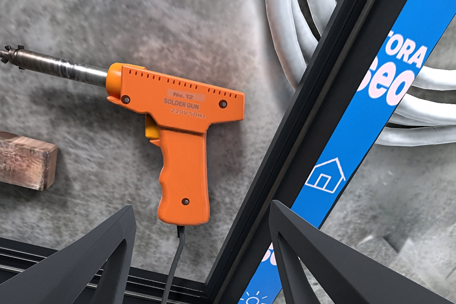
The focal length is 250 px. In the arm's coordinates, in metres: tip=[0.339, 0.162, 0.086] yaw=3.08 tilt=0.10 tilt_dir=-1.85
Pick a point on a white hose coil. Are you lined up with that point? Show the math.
White hose coil: at (291, 35)
Where the gripper would land: (200, 144)
Gap right in the image ~ 0.066 m
Gap up in the image ~ 0.078 m
Image right, in the arm's axes = (cos(yaw), sin(yaw)) = (cos(3.08), sin(3.08)) = (-0.998, 0.062)
Image up, in the arm's axes = (-sin(yaw), cos(yaw)) = (-0.062, -0.998)
Move = gap right * image right + gap up * image up = 0.066 * (-0.998, 0.062) + 0.078 * (-0.062, -0.998) = (-0.071, -0.074) m
Goal = tip + move = (0.339, 0.162) + (-0.071, -0.074) = (0.268, 0.088) m
Length of the move = sqrt((-0.071)**2 + (-0.074)**2) = 0.103 m
Lined up (within 0.02 m)? 0.103 >= 0.02, so no
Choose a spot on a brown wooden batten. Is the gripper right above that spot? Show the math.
Brown wooden batten: at (18, 168)
Where the gripper would land: (200, 144)
Gap right in the image ~ -0.157 m
Gap up in the image ~ -0.024 m
Image right, in the arm's axes = (cos(yaw), sin(yaw)) = (cos(3.08), sin(3.08)) = (-0.998, 0.062)
Image up, in the arm's axes = (-sin(yaw), cos(yaw)) = (-0.062, -0.998)
Move = gap right * image right + gap up * image up = -0.157 * (-0.998, 0.062) + (-0.024) * (-0.062, -0.998) = (0.158, 0.014) m
Goal = tip + move = (0.339, 0.162) + (0.158, 0.014) = (0.497, 0.176) m
Length of the move = sqrt(0.158**2 + 0.014**2) = 0.159 m
Lined up (within 0.02 m)? 0.159 >= 0.02, so no
